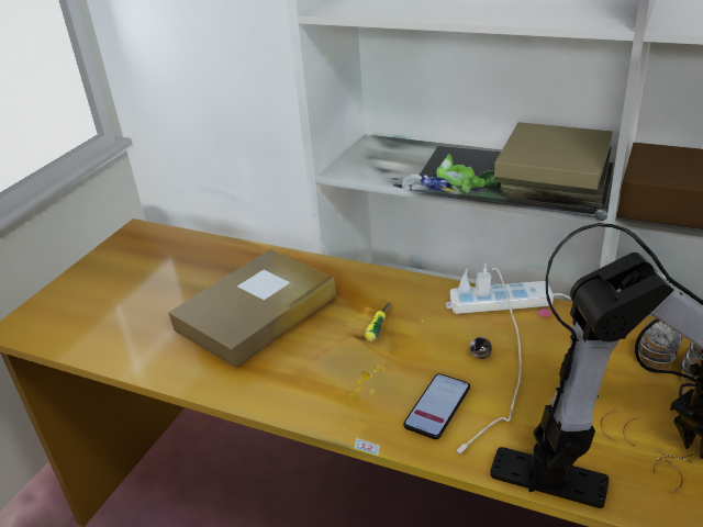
Prompt: depth check: the smartphone at column 434, row 424 vs the point at column 536, row 294, which is farther
Use a full sentence.
Response: When the smartphone at column 434, row 424 and the point at column 536, row 294 are compared by camera distance, the farther is the point at column 536, row 294.

Prompt: depth check: the point at column 523, row 468 vs the black tray at column 494, row 195, which is farther
Use a full sentence.
Response: When the point at column 523, row 468 and the black tray at column 494, row 195 are compared by camera distance, the farther is the black tray at column 494, row 195.

Prompt: depth check: the cardboard box at column 248, row 299 vs the point at column 405, row 423, which is farther
Use a full sentence.
Response: When the cardboard box at column 248, row 299 and the point at column 405, row 423 are compared by camera distance, the farther is the cardboard box at column 248, row 299.

Prompt: depth check: the point at column 625, row 480 vs the white power strip at column 464, row 303, which is farther
Use a full sentence.
Response: When the point at column 625, row 480 and the white power strip at column 464, row 303 are compared by camera distance, the farther is the white power strip at column 464, row 303.

Prompt: How far off is the point at column 676, row 381 from whoever took this picture? No need to be exact. Use a full sentence.
Response: In camera coordinates, the point at column 676, row 381 has a depth of 1.5 meters.

Prompt: Can you tell how far the point at column 226, row 316 is from the camera? No need to be exact. Use a full sentence.
Response: The distance from the camera to the point at column 226, row 316 is 1.7 meters.

